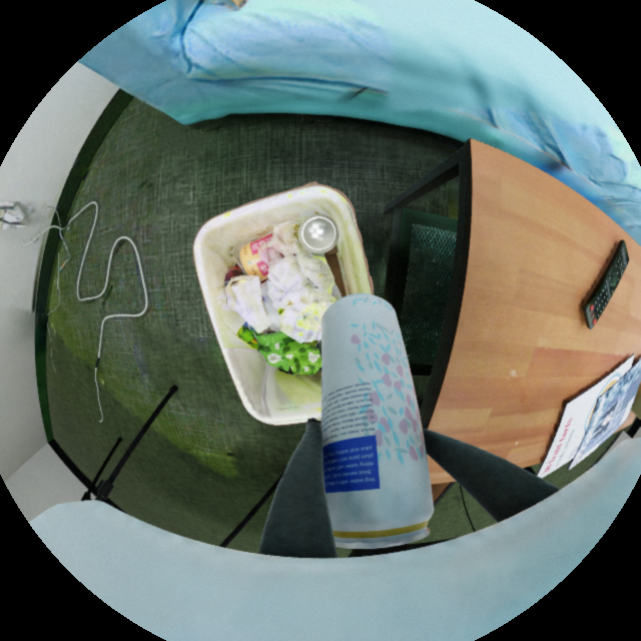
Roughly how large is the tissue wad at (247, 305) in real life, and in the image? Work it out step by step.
Real size ≈ 8.6 cm
Edges: (239, 276), (255, 331)
Size in pixels = sqrt((255 - 239)^2 + (331 - 276)^2) = 57 px
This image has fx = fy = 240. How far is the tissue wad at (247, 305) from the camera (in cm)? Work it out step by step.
Distance from the camera = focal length * real size / size in pixels = 240 * 8.6 / 57 = 36.2 cm
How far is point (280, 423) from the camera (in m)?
0.37
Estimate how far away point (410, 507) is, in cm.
7.6
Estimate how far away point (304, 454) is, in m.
0.09
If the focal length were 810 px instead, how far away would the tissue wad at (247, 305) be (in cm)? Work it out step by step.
Distance from the camera = focal length * real size / size in pixels = 810 * 8.6 / 57 = 122.2 cm
